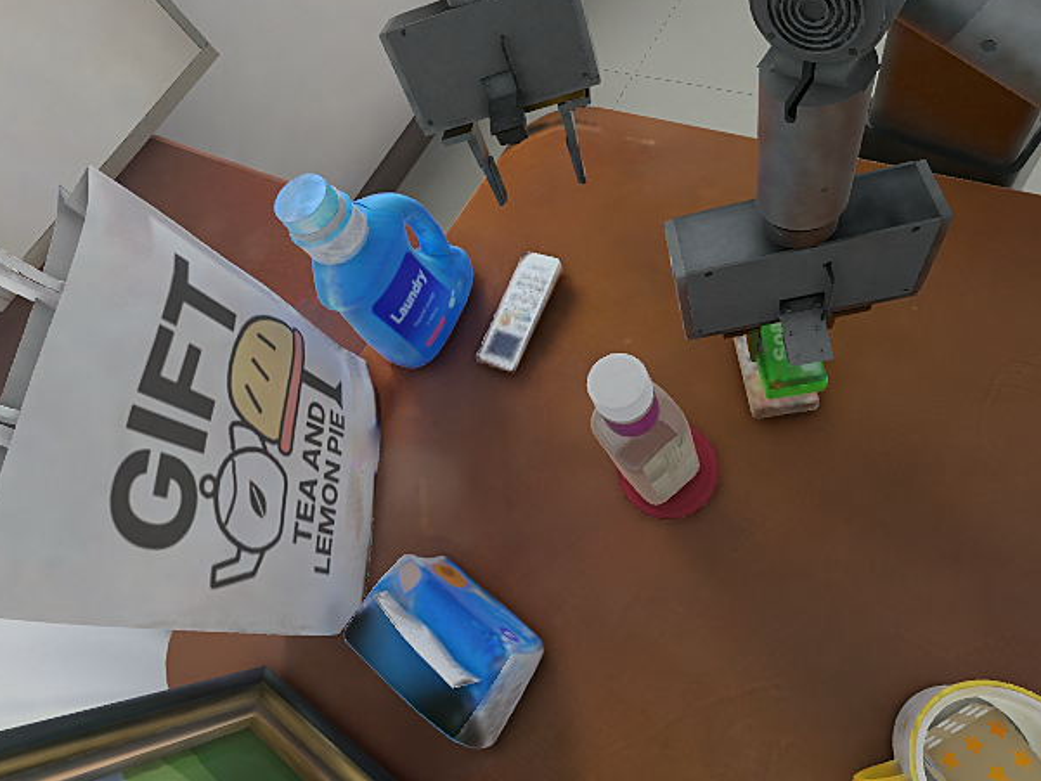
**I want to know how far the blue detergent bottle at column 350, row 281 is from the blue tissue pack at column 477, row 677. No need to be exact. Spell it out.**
fourteen inches

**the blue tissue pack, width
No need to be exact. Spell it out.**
six inches

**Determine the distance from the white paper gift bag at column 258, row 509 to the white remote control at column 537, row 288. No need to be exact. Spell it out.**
thirteen inches

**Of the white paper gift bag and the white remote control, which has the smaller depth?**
the white paper gift bag

